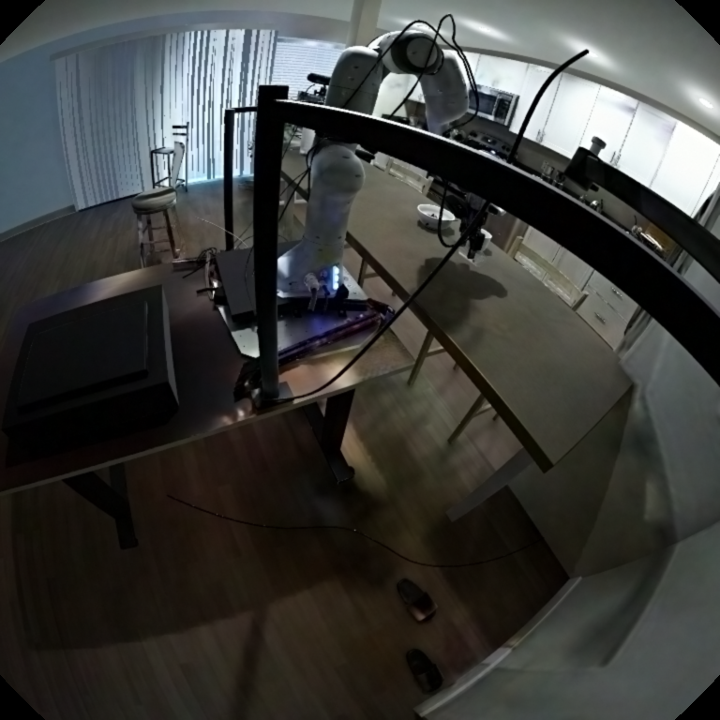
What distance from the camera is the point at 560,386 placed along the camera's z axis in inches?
30.46

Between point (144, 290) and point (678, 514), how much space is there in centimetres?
187.7

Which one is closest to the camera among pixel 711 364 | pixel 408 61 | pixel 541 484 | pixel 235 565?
pixel 711 364

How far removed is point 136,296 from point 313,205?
1.681ft

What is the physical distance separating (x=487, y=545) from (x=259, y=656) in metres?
1.11

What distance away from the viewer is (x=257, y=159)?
1.074 ft

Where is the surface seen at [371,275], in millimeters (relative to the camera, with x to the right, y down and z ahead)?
(79, -569, 2162)

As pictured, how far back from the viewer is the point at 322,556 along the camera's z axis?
1196 millimetres

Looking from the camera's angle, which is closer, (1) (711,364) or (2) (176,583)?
(1) (711,364)

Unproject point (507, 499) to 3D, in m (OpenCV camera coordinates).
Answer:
(0.763, 0.720, 1.483)

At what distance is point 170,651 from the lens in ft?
2.54

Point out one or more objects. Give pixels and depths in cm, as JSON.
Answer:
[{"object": "slipper", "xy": [424, 665], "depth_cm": 89.1}, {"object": "black rectangular box", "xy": [77, 349], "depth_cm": 54.3}, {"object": "stool", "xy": [156, 199], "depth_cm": 169.4}]

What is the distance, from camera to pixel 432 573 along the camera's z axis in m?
1.20

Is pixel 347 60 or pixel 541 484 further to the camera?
pixel 541 484

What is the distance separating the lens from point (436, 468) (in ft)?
5.12

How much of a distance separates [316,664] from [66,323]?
1415 millimetres

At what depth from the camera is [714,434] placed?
1.901 ft

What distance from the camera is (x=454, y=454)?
1.63 m
